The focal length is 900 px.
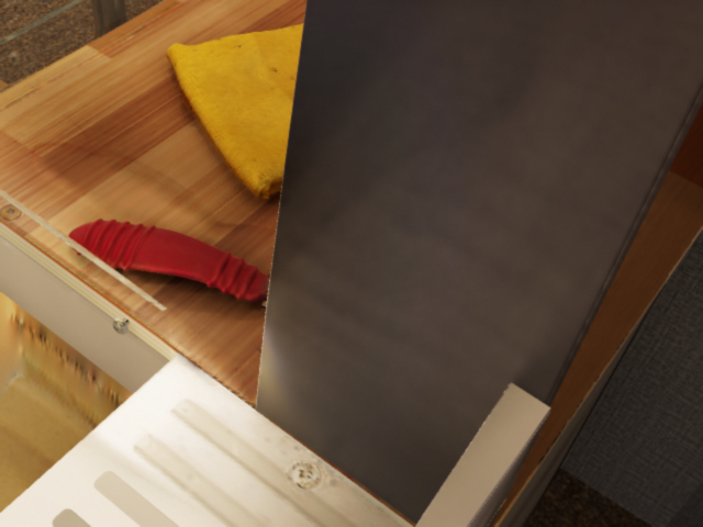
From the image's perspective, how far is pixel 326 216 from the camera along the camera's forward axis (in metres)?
0.227

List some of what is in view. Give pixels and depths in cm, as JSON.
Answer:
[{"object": "spoon", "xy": [127, 239], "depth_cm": 34.9}]

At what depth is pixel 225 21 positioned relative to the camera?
1.543 feet

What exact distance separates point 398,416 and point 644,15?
151 mm

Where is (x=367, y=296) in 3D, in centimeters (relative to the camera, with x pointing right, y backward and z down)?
(0.4, -23.8, 0.9)

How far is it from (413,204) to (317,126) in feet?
0.094

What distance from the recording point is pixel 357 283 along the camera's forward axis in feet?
0.778

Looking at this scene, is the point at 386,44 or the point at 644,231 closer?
the point at 386,44

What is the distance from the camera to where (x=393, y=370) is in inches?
9.94

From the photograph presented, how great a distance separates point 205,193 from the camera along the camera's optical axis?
38.8 cm

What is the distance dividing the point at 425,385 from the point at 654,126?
0.369 ft

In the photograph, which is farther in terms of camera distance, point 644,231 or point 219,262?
point 644,231

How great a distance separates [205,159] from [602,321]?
184 mm

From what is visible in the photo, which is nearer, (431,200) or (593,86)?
(593,86)

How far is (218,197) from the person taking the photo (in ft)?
1.271

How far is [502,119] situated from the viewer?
175 mm

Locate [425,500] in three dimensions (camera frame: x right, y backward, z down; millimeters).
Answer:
(23, -285, 75)

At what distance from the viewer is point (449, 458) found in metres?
0.262
